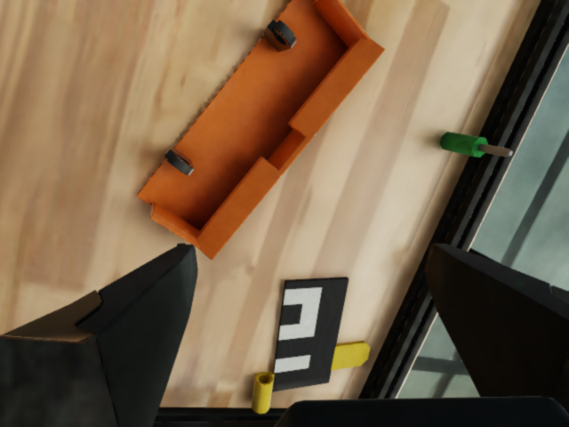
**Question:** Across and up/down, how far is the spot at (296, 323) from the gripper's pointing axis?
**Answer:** Right 1 mm / down 126 mm

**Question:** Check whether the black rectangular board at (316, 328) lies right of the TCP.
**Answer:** Yes

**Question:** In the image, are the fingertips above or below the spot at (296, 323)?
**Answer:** Above

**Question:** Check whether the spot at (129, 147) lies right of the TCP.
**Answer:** No

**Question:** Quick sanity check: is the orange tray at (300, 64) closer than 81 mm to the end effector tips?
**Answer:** No

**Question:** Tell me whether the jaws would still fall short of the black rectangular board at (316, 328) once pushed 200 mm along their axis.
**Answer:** No

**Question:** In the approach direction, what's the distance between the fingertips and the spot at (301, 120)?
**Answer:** 108 mm

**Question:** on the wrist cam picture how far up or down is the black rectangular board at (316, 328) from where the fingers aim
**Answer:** Down 135 mm

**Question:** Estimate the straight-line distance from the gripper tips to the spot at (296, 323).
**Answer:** 176 mm

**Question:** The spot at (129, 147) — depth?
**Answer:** 201 mm

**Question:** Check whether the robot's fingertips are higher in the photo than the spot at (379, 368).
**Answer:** Yes

